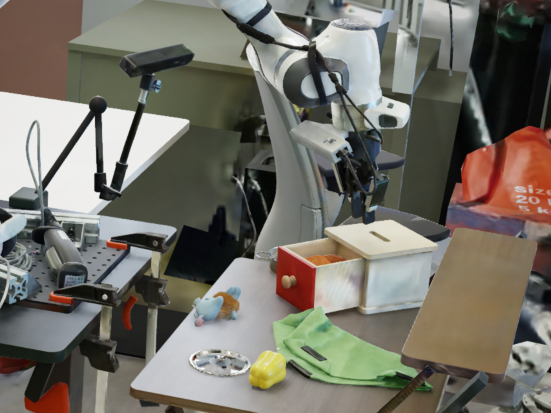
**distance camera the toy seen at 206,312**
2.46 m

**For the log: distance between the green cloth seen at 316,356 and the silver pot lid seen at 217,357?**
0.16 m

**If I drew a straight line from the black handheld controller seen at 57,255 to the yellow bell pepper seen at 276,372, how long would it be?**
0.40 m

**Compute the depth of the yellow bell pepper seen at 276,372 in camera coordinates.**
2.24 m

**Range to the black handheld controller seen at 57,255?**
2.35 m

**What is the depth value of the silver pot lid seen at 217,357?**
2.31 m

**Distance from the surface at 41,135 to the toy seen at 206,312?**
1.03 m

